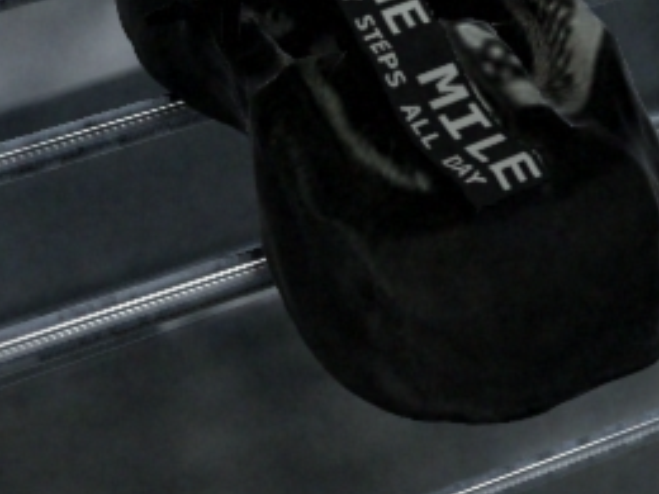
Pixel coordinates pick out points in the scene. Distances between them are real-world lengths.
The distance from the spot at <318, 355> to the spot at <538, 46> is 8.1 cm.
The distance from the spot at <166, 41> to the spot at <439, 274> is 12.9 cm.
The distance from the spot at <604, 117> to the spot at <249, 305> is 35.6 cm.
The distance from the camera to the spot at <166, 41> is 48.8 cm.
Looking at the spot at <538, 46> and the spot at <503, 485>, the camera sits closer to the spot at <538, 46>.
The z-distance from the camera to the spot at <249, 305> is 74.7 cm.
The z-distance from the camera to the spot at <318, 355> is 41.4 cm.
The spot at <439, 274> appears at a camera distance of 38.6 cm.
